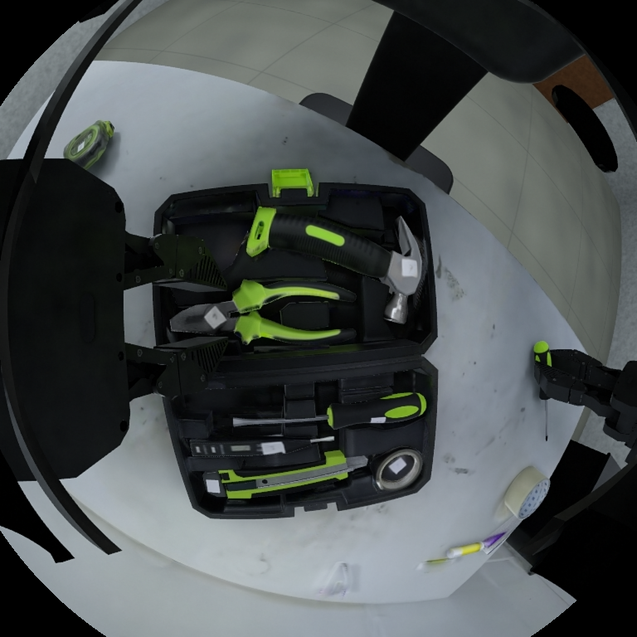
Prompt: What distance is the black voltage tester near (x=286, y=445) from the camera at? Use mm.
Response: 208 mm.

Prompt: Under 300 mm from the camera, the green handled pliers near (x=215, y=313)?
Response: Yes.

Prompt: Find the depth of the beige tape roll near (x=532, y=493). Use mm.
Response: 294 mm.

Prompt: i need the depth for the spot at (x=142, y=267)
Use mm.
Response: 107 mm.

Prompt: Camera-wise, the spot at (x=375, y=430) or the spot at (x=181, y=255), which is closer?
Response: The spot at (x=181, y=255).

Prompt: Guess how far the spot at (x=150, y=350) is from the lens. Use mm.
Response: 100 mm.

